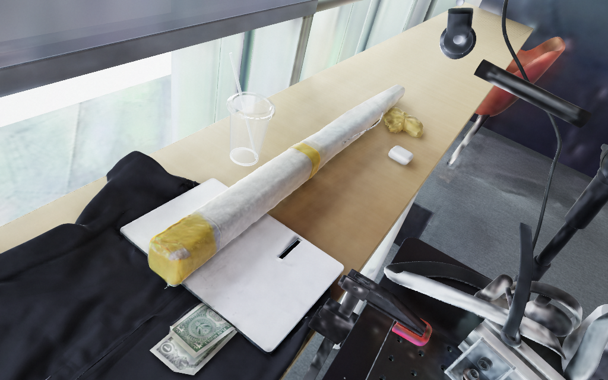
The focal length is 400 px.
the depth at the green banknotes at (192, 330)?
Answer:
It's roughly 19.8 inches from the lens.
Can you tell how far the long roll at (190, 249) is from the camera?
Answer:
That's 21.0 inches.
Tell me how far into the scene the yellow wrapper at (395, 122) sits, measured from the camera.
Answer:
Maybe 42.0 inches.
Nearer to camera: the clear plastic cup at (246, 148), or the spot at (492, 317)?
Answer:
The spot at (492, 317) is in front.
